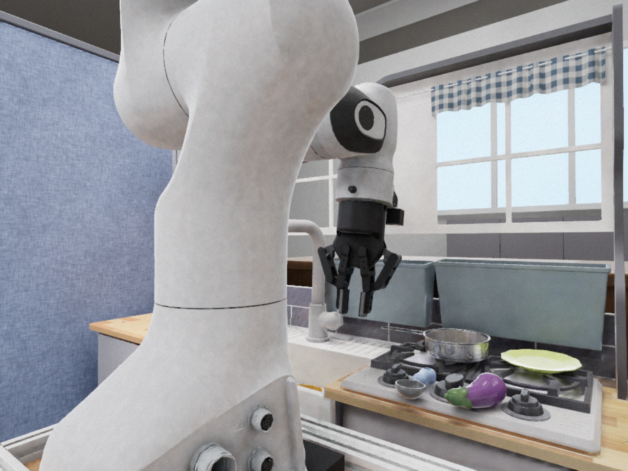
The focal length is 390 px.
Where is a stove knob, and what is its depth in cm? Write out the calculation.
Pixel: (520, 404)
Edge pixels: (514, 395), (533, 416)
Apparent span = √((533 - 514)² + (416 - 395)²) = 28 px
True span ≈ 3.0 cm
Depth = focal length × true span / apparent span = 390 × 3.0 / 28 = 41.8 cm
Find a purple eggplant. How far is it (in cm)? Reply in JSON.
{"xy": [485, 389], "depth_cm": 44.4}
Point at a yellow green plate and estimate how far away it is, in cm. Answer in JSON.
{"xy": [544, 365], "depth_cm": 52.9}
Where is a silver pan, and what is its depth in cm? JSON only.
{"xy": [443, 340], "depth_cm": 64.3}
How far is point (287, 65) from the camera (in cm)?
24.8
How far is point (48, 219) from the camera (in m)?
0.937
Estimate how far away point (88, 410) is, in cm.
26.3
